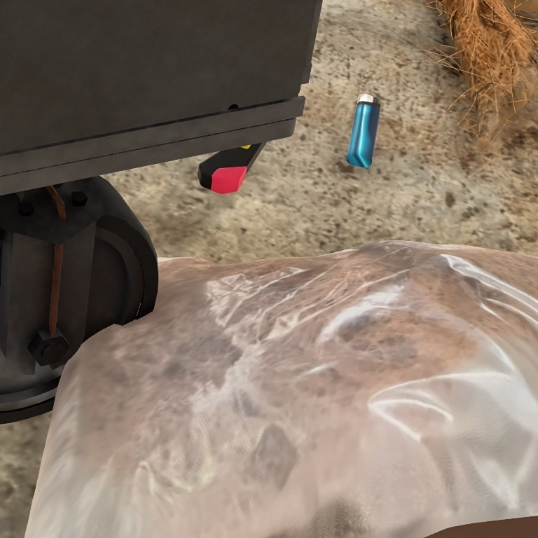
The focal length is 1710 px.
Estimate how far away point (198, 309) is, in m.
0.913
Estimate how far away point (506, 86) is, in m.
1.251
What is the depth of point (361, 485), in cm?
79.4
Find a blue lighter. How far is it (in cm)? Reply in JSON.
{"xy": [359, 140], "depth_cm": 120.5}
